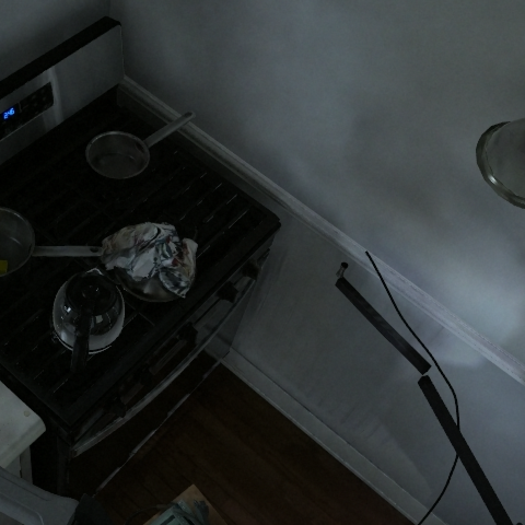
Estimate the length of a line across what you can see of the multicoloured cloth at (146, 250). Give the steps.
True span ≈ 22.2 cm
Edge pixels: (105, 238), (195, 266)
Span in the image = √((195 - 105)² + (266 - 238)²) = 94 px
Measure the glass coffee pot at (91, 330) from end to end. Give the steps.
True span ≈ 17.1 cm
Edge pixels: (59, 340), (116, 287)
Span in the image = √((116 - 59)² + (340 - 287)²) = 78 px
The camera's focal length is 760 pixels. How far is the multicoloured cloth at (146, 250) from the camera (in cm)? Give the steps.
Distance from the camera = focal length · true span / span in the image = 760 · 22.2 / 94 = 179.5 cm
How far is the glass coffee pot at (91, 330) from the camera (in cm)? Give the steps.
Distance from the camera = focal length · true span / span in the image = 760 · 17.1 / 78 = 166.6 cm
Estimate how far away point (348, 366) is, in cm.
223.5
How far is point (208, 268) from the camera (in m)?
1.84
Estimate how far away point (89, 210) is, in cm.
192.6
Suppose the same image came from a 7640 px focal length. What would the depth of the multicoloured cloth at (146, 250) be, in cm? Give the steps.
Distance from the camera = focal length · true span / span in the image = 7640 · 22.2 / 94 = 1804.3 cm
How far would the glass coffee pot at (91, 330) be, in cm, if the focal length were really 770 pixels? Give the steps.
Distance from the camera = focal length · true span / span in the image = 770 · 17.1 / 78 = 168.8 cm
